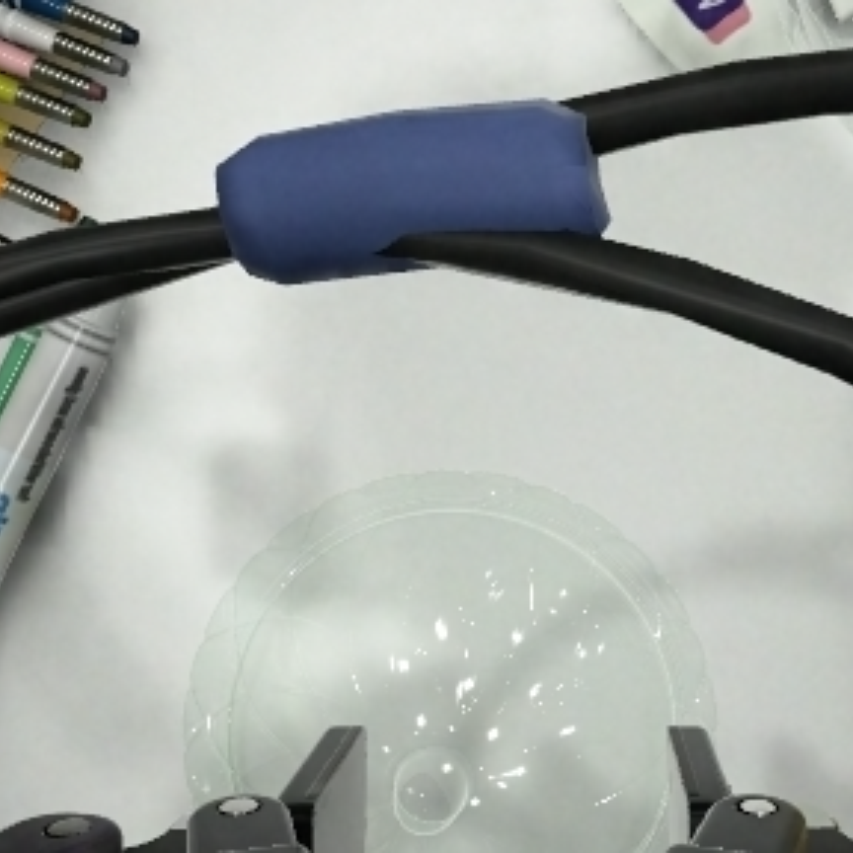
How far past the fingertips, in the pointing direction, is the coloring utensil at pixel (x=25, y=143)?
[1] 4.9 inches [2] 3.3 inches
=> 2
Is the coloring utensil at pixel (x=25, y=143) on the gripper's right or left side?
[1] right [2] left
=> 2
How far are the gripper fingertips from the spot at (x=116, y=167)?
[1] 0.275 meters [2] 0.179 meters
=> 2
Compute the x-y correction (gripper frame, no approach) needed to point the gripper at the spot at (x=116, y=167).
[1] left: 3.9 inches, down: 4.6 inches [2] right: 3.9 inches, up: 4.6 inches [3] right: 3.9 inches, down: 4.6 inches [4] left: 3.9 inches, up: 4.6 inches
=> 4
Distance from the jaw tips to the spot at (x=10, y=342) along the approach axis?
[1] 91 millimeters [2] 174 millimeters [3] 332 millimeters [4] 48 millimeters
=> 1
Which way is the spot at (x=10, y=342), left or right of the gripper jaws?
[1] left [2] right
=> 1
